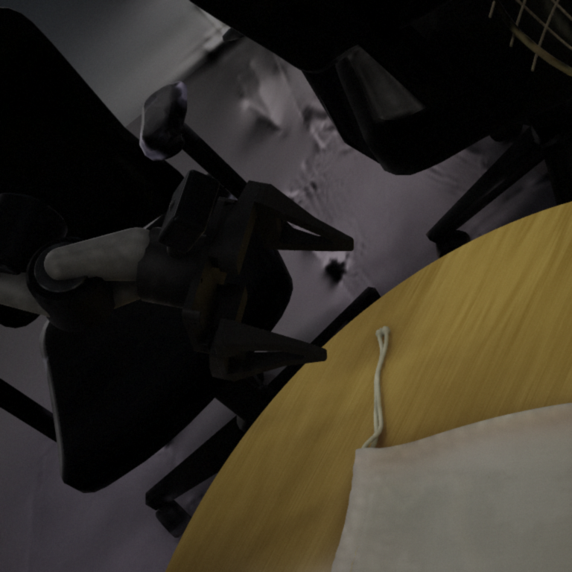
[request] Now determine: the spot at (26,106) or the wire chair near (522,36), which is farther from the camera?
[reply] the spot at (26,106)
[request] I'm trying to tell which is farther from the camera, the spot at (197,383) or the spot at (101,104).
[reply] the spot at (101,104)
[request] Tell me the distance between the spot at (427,123) and the wire chair near (522,36).
[reply] 1.0 ft
[request] Farther one, the spot at (503,558) or the spot at (427,123)?
[reply] the spot at (427,123)
[request] I'm wondering how far the spot at (26,106) is from the spot at (102,483).
[reply] 2.3 ft
[request] What's the distance from my viewpoint to the spot at (103,393)?
[reply] 5.7 ft
[request] Measure the spot at (103,393) to the spot at (197,383), straight line.
[reply] 0.8 ft
[request] What is the Euclidean distance between the spot at (503,558) and the spot at (101,104)?
[reply] 4.7 ft
